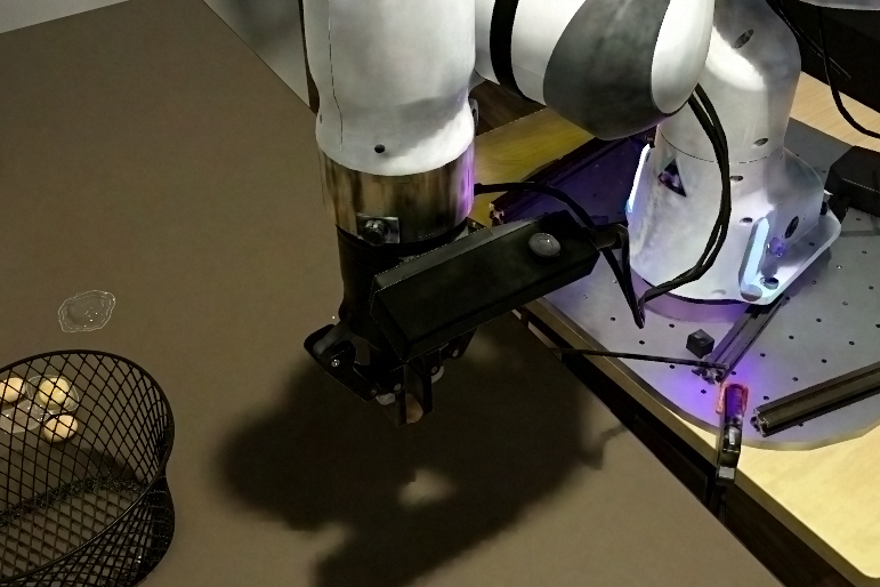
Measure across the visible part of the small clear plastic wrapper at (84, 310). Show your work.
Real size ≈ 4.7 cm
Edge pixels: (58, 312), (112, 309)
Size in the image = √((112 - 58)² + (312 - 309)²) = 54 px
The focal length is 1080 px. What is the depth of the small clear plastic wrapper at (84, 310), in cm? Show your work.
Depth = focal length × real size / size in the image = 1080 × 4.7 / 54 = 94.0 cm
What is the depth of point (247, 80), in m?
1.223
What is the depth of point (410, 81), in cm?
53.2
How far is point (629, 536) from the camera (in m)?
0.783
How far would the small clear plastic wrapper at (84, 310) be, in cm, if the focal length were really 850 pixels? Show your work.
Depth = focal length × real size / size in the image = 850 × 4.7 / 54 = 74.0 cm
